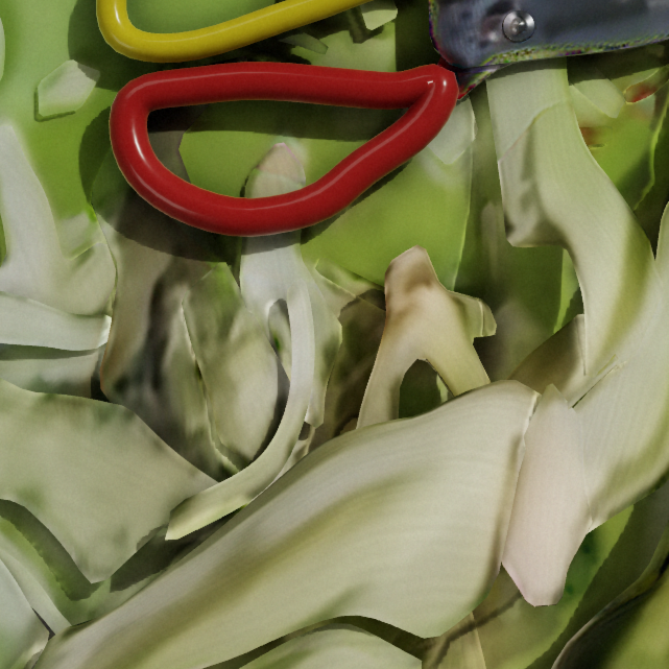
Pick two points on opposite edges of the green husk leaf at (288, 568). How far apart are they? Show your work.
Actual span ~ 15.1 cm
Endpoints: (41, 653), (515, 491)
Apparent span = sqrt((515 - 41)**2 + (653 - 491)**2) = 501 px
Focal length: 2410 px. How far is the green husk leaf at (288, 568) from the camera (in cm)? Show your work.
Distance from the camera = focal length * actual span / apparent span = 2410 * 15.1 / 501 = 72.6 cm
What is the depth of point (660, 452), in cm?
67.4
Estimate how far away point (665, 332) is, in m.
0.679
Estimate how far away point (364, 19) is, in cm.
74.1
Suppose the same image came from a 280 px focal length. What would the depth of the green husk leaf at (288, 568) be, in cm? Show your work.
Distance from the camera = focal length * actual span / apparent span = 280 * 15.1 / 501 = 8.4 cm
